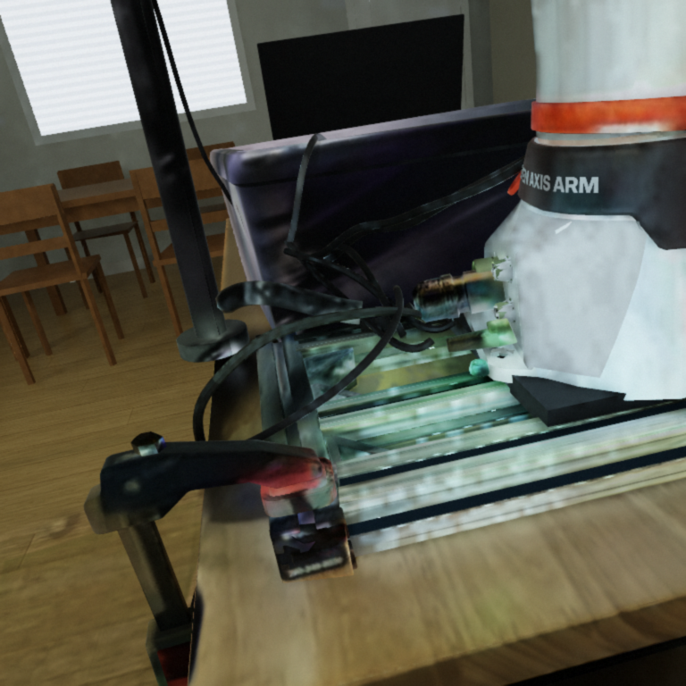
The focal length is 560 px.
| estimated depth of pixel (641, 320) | 0.306 metres |
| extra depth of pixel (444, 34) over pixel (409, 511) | 0.621 metres |
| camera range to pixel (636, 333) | 0.309 metres |
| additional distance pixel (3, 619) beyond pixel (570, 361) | 0.963 metres |
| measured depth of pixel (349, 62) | 0.910 metres |
